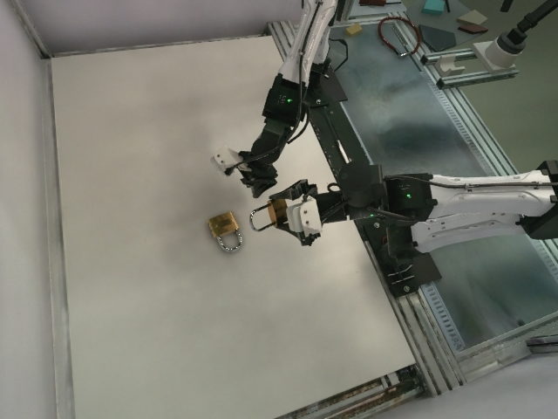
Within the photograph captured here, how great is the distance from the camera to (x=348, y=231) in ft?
2.90

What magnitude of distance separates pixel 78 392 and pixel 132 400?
0.344 ft

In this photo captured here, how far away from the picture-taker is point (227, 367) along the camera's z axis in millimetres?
707

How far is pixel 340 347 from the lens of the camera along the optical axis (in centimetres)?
75.4

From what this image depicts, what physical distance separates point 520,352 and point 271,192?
72.6 centimetres

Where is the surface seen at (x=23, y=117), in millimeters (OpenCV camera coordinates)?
(-621, -224, 813)

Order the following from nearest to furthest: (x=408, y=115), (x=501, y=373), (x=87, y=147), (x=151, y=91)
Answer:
(x=501, y=373), (x=87, y=147), (x=151, y=91), (x=408, y=115)

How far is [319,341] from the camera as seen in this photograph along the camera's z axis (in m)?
0.75

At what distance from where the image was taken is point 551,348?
2.477 ft

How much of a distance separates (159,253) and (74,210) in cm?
23.7

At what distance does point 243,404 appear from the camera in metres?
0.68

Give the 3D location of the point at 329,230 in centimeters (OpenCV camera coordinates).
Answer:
(13.2, 5.6, 87.9)

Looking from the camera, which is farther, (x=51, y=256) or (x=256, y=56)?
(x=256, y=56)

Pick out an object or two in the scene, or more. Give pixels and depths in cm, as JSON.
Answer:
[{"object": "brass padlock", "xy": [218, 224], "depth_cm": 82.5}, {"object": "tan flat block", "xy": [472, 21], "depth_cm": 136.4}, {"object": "dark flat block", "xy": [436, 37], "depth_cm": 128.8}, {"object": "teal block", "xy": [438, 8], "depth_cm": 136.2}]

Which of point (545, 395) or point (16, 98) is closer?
point (545, 395)

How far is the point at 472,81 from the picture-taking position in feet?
3.96

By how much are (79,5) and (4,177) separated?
0.62 metres

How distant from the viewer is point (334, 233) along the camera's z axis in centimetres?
87.8
